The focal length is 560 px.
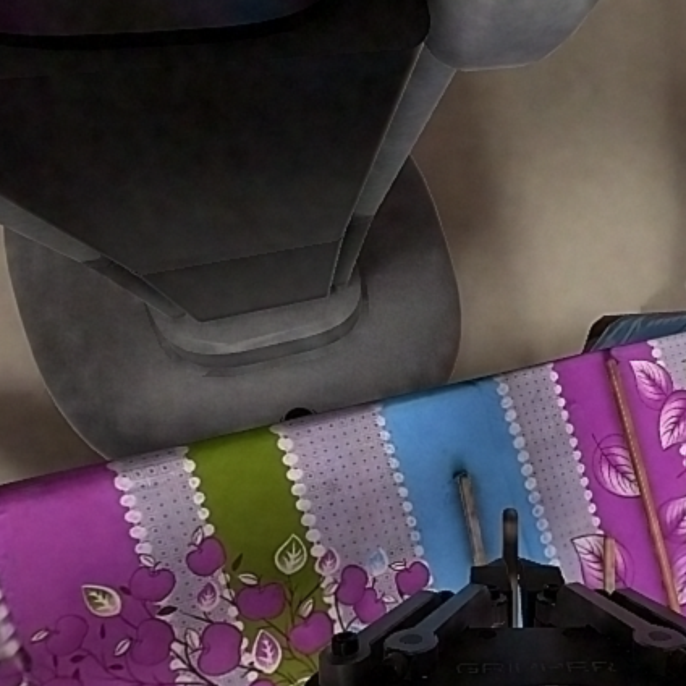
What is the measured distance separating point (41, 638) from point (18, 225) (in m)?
0.201

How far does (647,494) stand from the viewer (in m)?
0.314

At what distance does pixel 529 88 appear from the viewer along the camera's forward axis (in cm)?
117.2

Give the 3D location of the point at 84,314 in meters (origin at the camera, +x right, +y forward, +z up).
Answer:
(-0.274, 0.799, 0.015)

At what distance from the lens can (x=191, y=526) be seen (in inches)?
12.59

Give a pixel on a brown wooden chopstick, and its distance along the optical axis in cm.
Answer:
(644, 486), 31.5 cm

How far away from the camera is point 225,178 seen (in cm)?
28.2

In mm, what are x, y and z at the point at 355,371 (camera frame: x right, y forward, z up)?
(39, 784, -52)

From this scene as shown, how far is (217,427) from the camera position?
76.8 centimetres

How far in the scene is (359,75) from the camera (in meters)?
0.199

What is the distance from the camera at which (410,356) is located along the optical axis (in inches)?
31.20

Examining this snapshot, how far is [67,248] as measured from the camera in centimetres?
39.8
